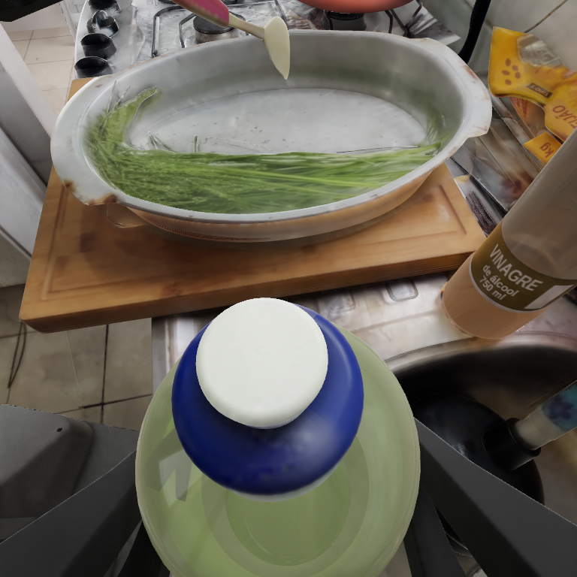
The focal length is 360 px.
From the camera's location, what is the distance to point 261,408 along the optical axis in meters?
0.04

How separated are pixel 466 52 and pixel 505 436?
1.825 ft

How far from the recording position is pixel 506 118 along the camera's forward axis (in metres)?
0.46

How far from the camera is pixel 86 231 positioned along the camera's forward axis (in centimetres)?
32.9

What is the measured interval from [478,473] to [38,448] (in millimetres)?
910

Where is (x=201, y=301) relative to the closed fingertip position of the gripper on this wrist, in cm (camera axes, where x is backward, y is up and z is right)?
(-19.7, 3.0, -7.3)

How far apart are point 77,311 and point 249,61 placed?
1.017ft

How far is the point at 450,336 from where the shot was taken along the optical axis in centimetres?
31.7

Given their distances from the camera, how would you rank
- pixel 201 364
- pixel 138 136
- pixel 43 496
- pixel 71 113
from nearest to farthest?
pixel 201 364 → pixel 71 113 → pixel 138 136 → pixel 43 496

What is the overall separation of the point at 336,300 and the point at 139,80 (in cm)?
29.1

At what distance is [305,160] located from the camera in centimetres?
33.1

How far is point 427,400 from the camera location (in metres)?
0.34

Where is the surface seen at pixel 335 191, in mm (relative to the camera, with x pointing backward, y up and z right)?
(-311, 83, 40)

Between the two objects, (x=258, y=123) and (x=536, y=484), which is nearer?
(x=536, y=484)

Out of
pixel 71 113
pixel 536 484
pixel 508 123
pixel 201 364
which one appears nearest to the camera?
pixel 201 364

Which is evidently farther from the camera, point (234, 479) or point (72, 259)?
point (72, 259)

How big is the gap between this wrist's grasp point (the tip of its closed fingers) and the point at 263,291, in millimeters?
206

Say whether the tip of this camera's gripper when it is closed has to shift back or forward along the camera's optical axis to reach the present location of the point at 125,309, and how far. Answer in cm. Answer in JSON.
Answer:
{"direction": "forward", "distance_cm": 18.6}

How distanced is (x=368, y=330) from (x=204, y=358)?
29.5cm

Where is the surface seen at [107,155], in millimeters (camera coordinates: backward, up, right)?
(-327, 119, -163)

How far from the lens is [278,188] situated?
0.32m

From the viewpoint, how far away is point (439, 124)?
35.3 cm

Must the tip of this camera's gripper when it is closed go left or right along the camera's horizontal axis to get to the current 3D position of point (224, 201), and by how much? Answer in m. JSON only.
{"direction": "left", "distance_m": 0.055}

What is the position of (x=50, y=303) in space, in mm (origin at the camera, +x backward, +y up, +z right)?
(-292, -12, -191)

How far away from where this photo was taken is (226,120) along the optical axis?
15.33 inches

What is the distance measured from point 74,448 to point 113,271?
0.71m

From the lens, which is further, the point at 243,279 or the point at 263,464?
the point at 243,279
